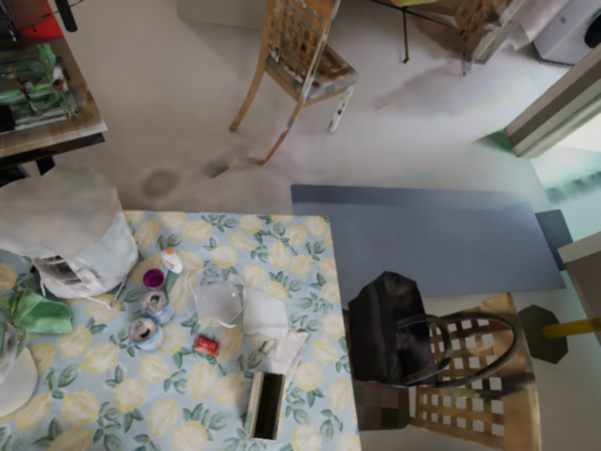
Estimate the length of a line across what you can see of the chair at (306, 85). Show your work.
True size ≈ 58.2 cm
Opposite edges: (256, 70), (349, 98)
Size in the image = √((349 − 256)² + (98 − 70)²) = 97 px
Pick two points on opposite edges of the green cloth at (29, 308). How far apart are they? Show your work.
True size ≈ 18.0 cm
Opposite edges: (6, 295), (70, 332)
Size in the image = √((70 − 6)² + (332 − 295)²) = 74 px
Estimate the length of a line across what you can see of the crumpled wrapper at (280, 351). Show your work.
True size ≈ 11.8 cm
Opposite edges: (260, 343), (299, 360)
Size in the image = √((299 − 260)² + (360 − 343)²) = 43 px
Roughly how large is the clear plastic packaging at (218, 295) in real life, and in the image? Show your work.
True size ≈ 17.2 cm
Opposite edges: (182, 293), (245, 298)
Size in the image = √((245 − 182)² + (298 − 293)²) = 63 px
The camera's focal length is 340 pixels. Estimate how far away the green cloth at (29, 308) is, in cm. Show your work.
Distance = focal length × true size / size in the image = 340 × 18.0 / 74 = 82.7 cm
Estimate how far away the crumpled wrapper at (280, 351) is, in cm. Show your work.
Distance = focal length × true size / size in the image = 340 × 11.8 / 43 = 93.3 cm
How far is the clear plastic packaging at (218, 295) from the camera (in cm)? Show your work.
Distance = focal length × true size / size in the image = 340 × 17.2 / 63 = 92.8 cm
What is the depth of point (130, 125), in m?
2.00
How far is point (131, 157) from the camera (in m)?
1.92
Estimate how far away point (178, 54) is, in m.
2.33
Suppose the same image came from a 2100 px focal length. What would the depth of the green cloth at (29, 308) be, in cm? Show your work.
Distance = focal length × true size / size in the image = 2100 × 18.0 / 74 = 510.8 cm
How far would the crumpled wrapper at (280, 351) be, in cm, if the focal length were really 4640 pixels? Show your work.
Distance = focal length × true size / size in the image = 4640 × 11.8 / 43 = 1273.3 cm
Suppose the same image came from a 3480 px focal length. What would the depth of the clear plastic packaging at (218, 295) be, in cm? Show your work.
Distance = focal length × true size / size in the image = 3480 × 17.2 / 63 = 950.1 cm
